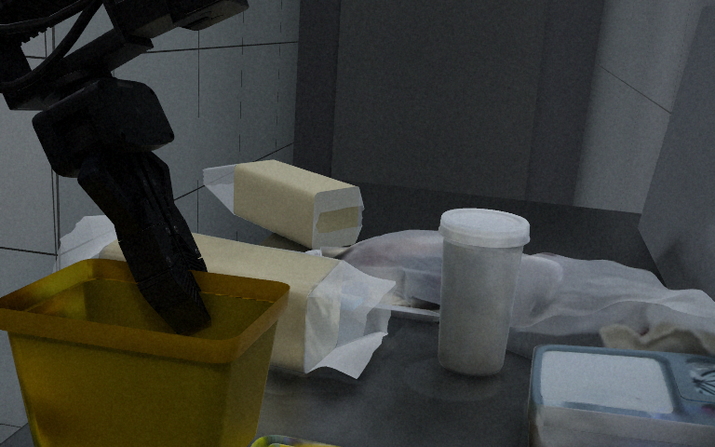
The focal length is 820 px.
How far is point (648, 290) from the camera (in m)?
0.78
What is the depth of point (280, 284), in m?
0.55
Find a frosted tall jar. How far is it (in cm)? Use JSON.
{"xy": [488, 297], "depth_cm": 72.9}
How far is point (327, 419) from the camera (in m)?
0.66
